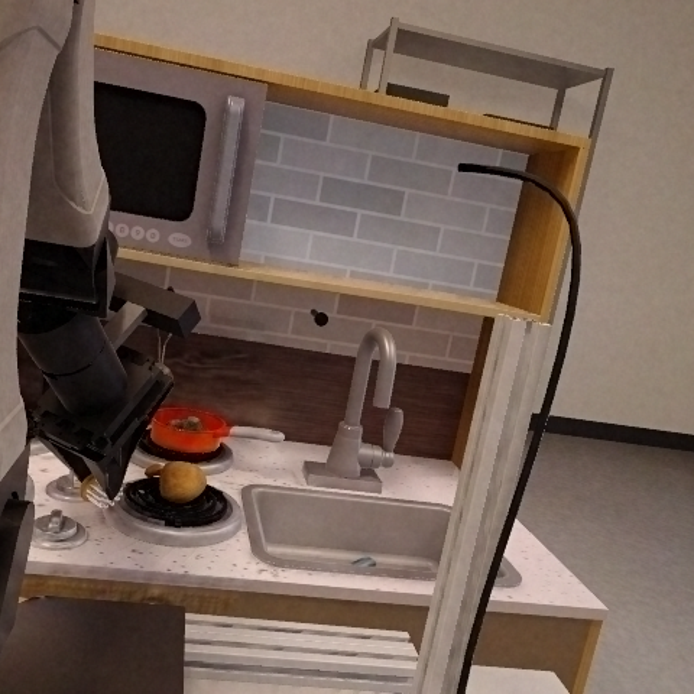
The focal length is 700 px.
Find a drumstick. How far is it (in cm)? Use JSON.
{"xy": [181, 486], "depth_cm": 66.8}
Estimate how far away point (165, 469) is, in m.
0.68
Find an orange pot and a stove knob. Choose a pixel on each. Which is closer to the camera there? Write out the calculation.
Orange pot: at (198, 446), depth ≈ 80.7 cm
Stove knob: at (65, 527), depth ≈ 60.1 cm
Compare the depths: 60.1 < 80.7
Closer to the camera: stove knob
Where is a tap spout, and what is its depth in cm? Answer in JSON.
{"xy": [386, 367], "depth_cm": 76.1}
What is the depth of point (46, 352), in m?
0.51
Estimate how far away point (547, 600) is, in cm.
64.7
